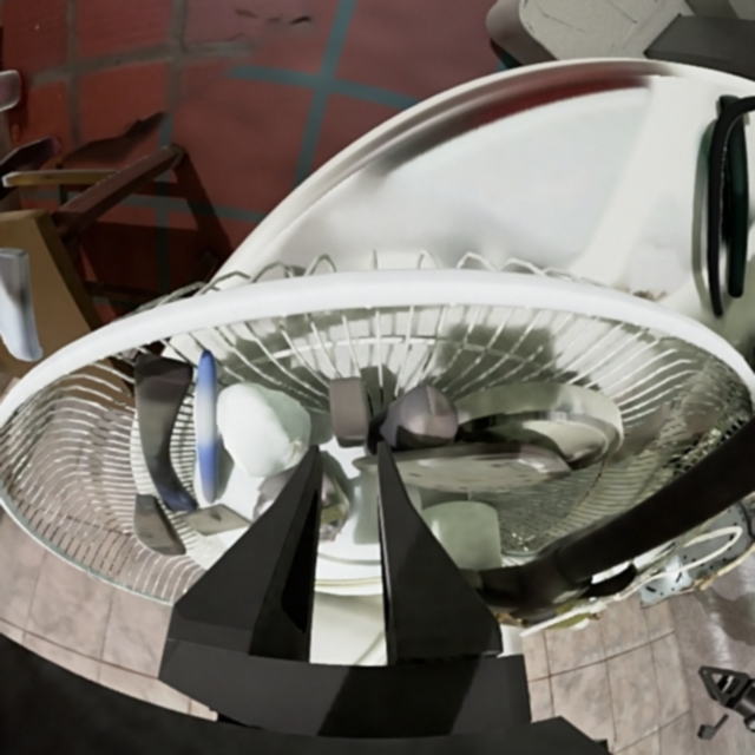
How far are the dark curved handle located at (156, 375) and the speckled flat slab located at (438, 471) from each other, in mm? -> 119
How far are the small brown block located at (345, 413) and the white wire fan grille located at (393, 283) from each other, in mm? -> 92
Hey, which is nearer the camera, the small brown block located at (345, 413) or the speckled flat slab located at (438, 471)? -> small brown block
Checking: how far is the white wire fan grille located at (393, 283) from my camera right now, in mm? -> 48
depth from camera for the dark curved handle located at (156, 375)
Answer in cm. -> 10.7
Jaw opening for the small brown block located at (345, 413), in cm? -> 1.2
